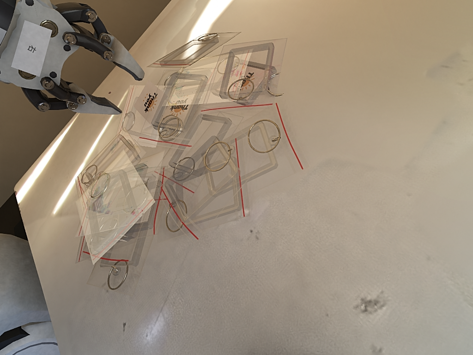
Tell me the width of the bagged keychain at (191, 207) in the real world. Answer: 3.5 inches
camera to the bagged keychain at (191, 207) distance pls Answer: 10.0 inches
